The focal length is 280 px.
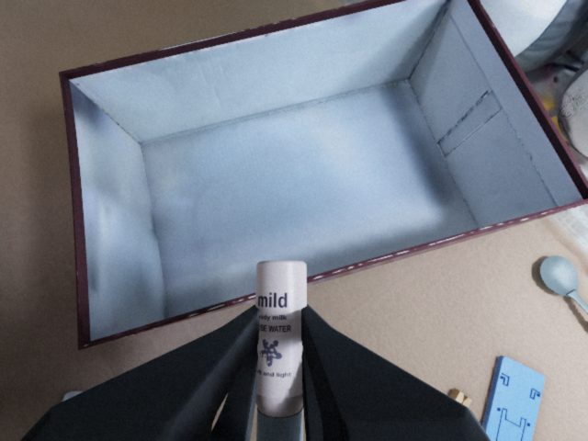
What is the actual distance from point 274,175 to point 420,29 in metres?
0.185

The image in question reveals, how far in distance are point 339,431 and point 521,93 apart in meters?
0.248

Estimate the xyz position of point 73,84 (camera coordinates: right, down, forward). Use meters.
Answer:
(-0.162, -0.100, 0.202)

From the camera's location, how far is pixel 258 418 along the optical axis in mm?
94

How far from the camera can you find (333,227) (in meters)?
0.268

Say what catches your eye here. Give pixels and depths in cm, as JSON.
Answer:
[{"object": "blue rectangular block", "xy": [501, 424], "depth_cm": 22.4}, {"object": "metal spoon", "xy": [559, 269], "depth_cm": 26.0}, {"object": "pink lotion tube", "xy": [286, 385], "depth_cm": 9.1}]

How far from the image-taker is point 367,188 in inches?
10.97

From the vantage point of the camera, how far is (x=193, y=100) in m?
0.250

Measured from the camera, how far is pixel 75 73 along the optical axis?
19.5 cm

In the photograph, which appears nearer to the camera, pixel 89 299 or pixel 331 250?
pixel 89 299

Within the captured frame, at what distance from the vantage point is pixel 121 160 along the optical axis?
0.784 feet

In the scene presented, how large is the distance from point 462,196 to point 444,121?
76mm

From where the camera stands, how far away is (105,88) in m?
0.214

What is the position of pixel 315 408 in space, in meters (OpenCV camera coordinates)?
(0.006, 0.056, 0.083)

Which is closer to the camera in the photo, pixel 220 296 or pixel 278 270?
pixel 278 270

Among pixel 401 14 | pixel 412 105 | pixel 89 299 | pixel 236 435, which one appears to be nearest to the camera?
pixel 236 435

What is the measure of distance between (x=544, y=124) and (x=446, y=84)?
3.92 inches

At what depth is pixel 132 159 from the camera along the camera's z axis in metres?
0.261
